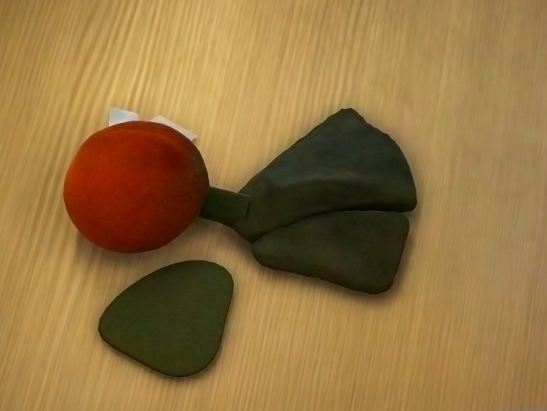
The range from the camera to the plush toy near <143, 185> is 123 centimeters.
Along the camera's viewing axis, the spot at <346, 110> is 132 centimeters out.
The camera is separated from the spot at <360, 226> by 126 centimeters.
A string stretched from the spot at <251, 101> to the plush toy near <143, 185> would measure 13 centimeters.
